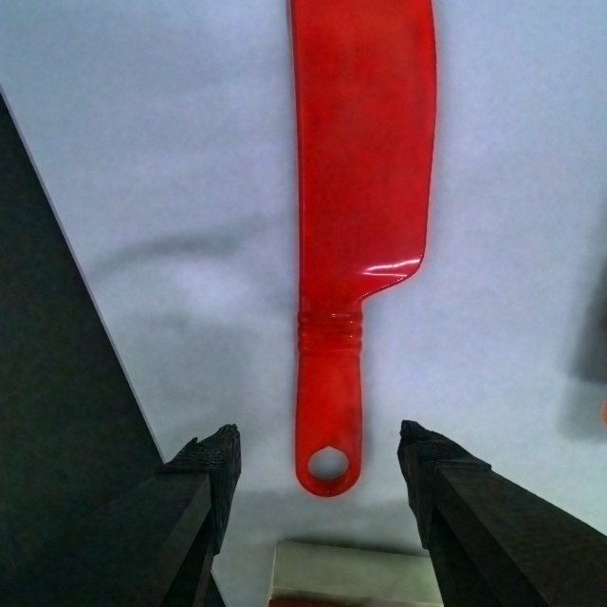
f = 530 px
Query: how far to the toy knife at (386, 164) from the fingertips
Use cm.
Result: 7.9
Query: How far must the jaws travel forward to reach the level of the point at (45, 449) (cm)?
Result: 5.4
Query: Exercise: find the lateral displacement from the fingertips to the point at (45, 449). Use cm. Count right as positive.
Result: -10.9
Query: How far do the fingertips need to slide left or right to match up with the point at (277, 209) (cm)? Count right as positive.
Result: -1.2
Query: is the point at (30, 105) left of the jaws
Return a boolean.
Result: true
Query: Along the viewing direction, how far away is the point at (277, 209) (cm)?
Result: 16.7
Query: What up/down adjustment of the end effector, in its own frame, centers it on the point at (45, 449) (cm)? Positive means down.
Result: +5.5
Query: At what distance from the camera does the point at (30, 105) appear (cm)?
Result: 15.5
